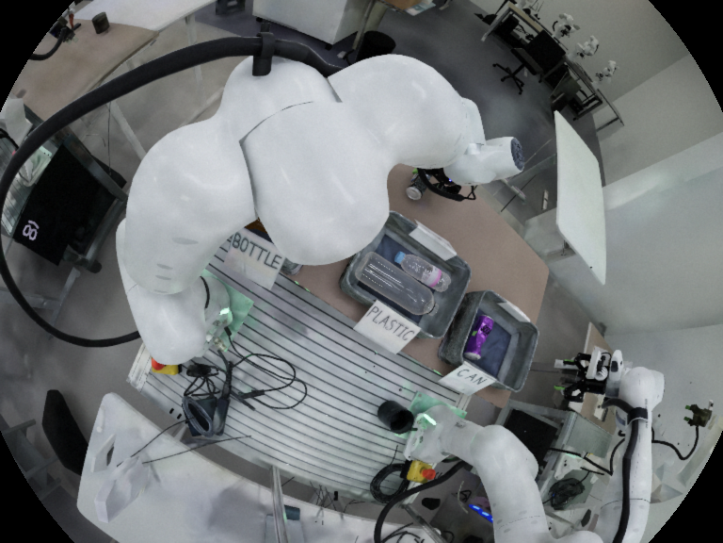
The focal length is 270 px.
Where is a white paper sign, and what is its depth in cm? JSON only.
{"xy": [466, 382], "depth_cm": 65.8}
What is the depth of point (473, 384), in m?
0.658
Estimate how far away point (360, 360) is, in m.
0.792
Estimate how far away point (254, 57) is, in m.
0.158
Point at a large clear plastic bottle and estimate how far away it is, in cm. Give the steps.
Position in the image: (395, 287)
Opposite edges: (360, 261), (436, 312)
Apparent size = sqrt((436 - 360)^2 + (312 - 261)^2) = 92 px
True size ≈ 23.4 cm
Depth = focal length * true size / apparent size = 270 * 23.4 / 92 = 68.7 cm
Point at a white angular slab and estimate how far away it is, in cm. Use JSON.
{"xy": [137, 478], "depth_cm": 32.9}
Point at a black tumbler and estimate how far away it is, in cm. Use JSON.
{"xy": [385, 413], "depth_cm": 72.8}
